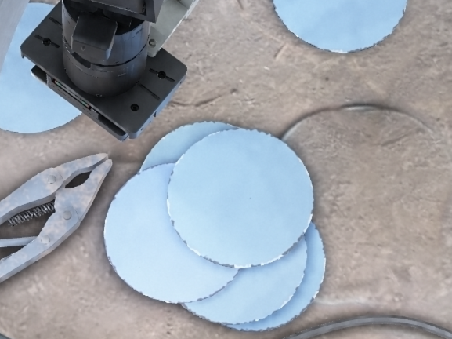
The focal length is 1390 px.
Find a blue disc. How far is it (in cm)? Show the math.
Position in the image: (139, 239)
Endpoints: (125, 182), (197, 301)
Size in the image = sqrt((197 - 125)^2 + (301 - 182)^2) = 139 px
True size: about 11.4 cm
Distance = focal length * true size / size in the image = 1390 * 11.4 / 139 = 114.0 cm
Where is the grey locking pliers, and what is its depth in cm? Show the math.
Position in the image: (34, 191)
Endpoints: (10, 194), (51, 251)
Size in the image = sqrt((51 - 10)^2 + (251 - 194)^2) = 70 px
True size: about 5.6 cm
Distance = focal length * true size / size in the image = 1390 * 5.6 / 70 = 111.2 cm
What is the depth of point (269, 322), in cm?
109.3
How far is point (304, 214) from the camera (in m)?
1.110
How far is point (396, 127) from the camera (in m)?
1.148
